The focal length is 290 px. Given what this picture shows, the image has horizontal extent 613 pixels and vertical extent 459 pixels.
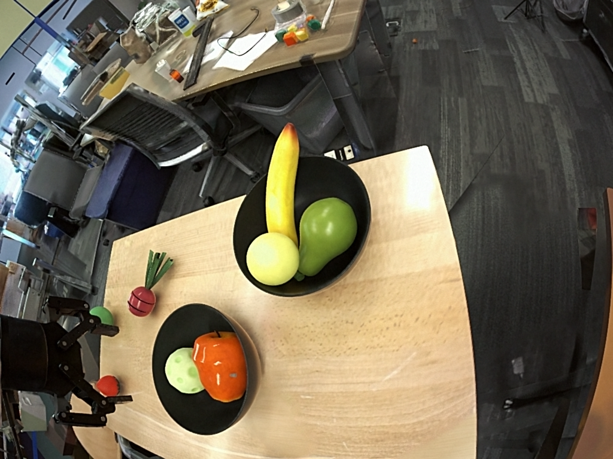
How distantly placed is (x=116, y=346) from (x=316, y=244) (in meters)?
0.497

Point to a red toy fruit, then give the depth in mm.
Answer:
(105, 386), 393 mm

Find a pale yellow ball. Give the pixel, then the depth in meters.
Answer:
(271, 266), 0.290 meters

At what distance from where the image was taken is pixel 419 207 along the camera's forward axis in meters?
0.325

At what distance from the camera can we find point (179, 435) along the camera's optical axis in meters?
0.341

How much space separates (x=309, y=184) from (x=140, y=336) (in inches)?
16.27

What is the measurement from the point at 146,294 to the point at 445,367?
456 millimetres

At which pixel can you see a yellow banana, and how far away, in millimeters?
(279, 206), 338 millimeters

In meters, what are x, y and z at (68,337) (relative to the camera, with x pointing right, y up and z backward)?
(-0.257, -0.117, -0.217)

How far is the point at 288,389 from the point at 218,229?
26.8 centimetres

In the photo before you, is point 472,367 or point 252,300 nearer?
point 472,367

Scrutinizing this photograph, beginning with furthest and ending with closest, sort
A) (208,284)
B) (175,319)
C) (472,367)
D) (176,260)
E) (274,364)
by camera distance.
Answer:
(176,260) > (208,284) > (175,319) > (274,364) > (472,367)

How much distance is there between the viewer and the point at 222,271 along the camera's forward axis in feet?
1.363

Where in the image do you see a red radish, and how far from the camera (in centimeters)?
(137, 299), 41.7 centimeters

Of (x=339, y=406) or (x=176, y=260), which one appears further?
(x=176, y=260)

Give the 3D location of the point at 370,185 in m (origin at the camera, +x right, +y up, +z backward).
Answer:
(0.083, 0.057, -0.364)

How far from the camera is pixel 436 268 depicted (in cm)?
29.3

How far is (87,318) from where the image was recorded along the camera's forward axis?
0.852 feet

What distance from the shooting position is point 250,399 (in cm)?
26.9

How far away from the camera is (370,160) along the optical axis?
37.7cm

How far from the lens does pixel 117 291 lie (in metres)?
0.527
